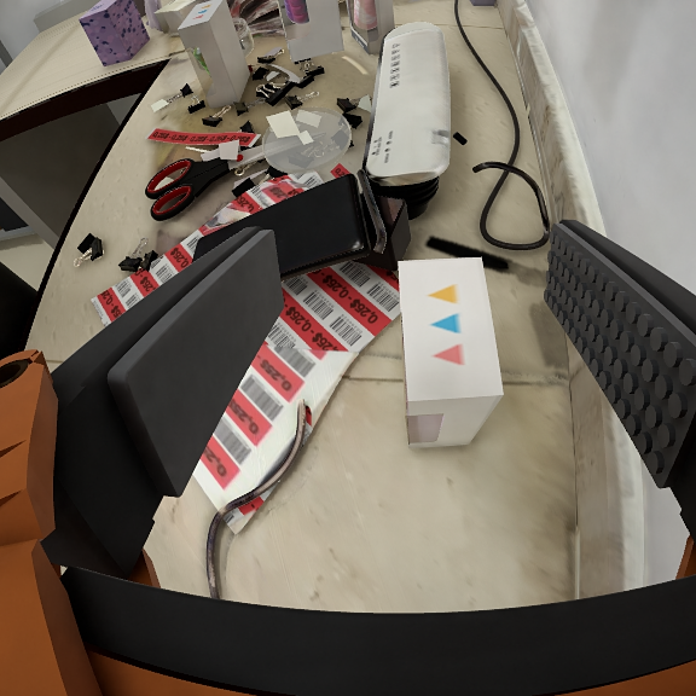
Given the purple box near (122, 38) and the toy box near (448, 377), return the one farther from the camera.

the purple box

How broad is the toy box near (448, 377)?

roughly 47 mm

